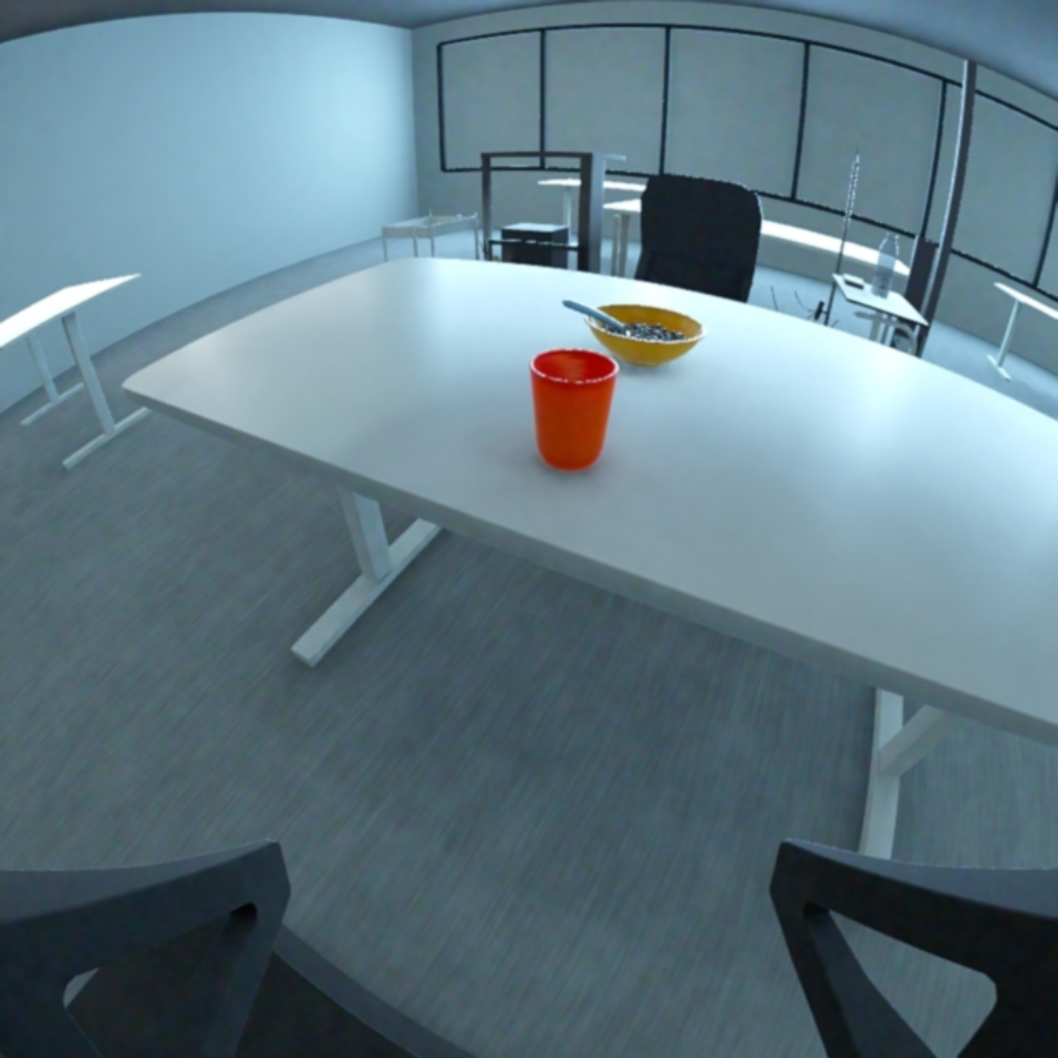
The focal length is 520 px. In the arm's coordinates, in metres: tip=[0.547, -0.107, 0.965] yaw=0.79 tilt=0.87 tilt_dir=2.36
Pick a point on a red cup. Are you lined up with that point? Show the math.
Red cup: pixel (565, 408)
Spot straight below the gripper: (528, 961)
Gap right in the image ≈ 0.028 m
Gap up in the image ≈ 0.329 m
Image right, in the arm's axes = (cos(yaw), sin(yaw)) = (cos(0.79), sin(0.79)) = (0.704, 0.710)
Image up, in the arm's axes = (-sin(yaw), cos(yaw)) = (-0.710, 0.704)
Move = gap right × image right + gap up × image up = 0.028 × (0.704, 0.710) + 0.329 × (-0.710, 0.704) = (-0.214, 0.251) m
Target = tip + move = (0.547, -0.107) + (-0.214, 0.251) = (0.333, 0.144) m
Distance to move = √((-0.214)² + 0.251²) = 0.330 m
Lined up (within 0.02 m)? 0.330 ≥ 0.02, so no
